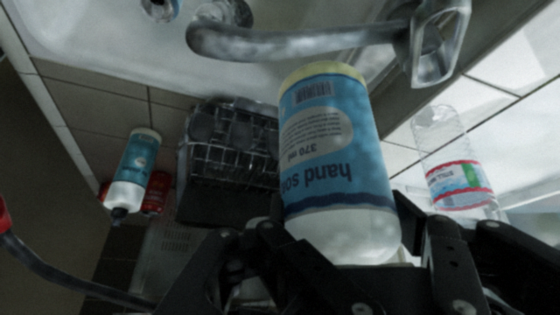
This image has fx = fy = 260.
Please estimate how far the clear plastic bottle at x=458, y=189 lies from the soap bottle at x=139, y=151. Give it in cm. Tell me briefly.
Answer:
Estimated: 55.0 cm.
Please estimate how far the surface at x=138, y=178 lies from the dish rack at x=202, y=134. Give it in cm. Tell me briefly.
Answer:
Estimated: 22.7 cm.
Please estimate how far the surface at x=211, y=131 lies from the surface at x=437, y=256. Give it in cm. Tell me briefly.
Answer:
Estimated: 34.2 cm.
